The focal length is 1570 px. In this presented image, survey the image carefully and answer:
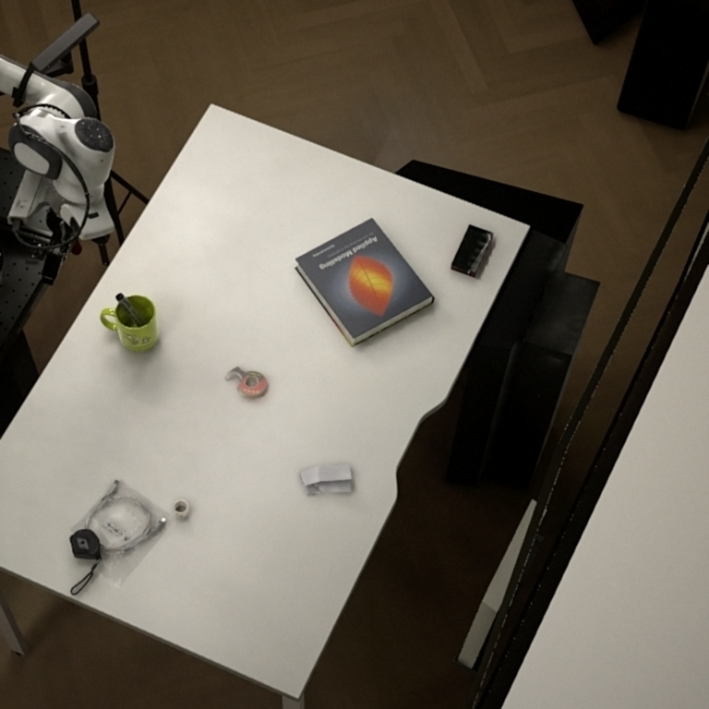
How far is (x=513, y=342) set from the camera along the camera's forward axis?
338.6 centimetres

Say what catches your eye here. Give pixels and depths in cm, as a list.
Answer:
- dark blue thick book (368,298): 335.6 cm
- clear plastic bag (141,522): 312.0 cm
- folded paper (330,475): 317.5 cm

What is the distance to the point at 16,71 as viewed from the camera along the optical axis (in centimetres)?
272.4

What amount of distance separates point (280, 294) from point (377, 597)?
87.8 centimetres

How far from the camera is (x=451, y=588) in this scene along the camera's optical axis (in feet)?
12.694

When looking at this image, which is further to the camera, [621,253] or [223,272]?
[621,253]

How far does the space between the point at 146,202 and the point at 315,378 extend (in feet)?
3.834

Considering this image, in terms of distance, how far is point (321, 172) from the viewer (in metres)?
3.571

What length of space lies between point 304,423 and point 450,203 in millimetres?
644

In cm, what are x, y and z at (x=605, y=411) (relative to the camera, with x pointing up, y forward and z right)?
(-14.9, 412.3, 65.7)

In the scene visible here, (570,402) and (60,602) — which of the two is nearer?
(60,602)

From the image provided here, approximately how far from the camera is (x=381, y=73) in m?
4.637

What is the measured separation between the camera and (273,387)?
3.294m

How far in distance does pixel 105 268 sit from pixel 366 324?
1.195m

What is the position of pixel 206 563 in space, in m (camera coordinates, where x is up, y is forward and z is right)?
(-0.412, 3.096, -0.292)

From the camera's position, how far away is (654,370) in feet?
13.739

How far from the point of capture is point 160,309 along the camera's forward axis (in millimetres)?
3380

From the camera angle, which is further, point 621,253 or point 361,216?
point 621,253
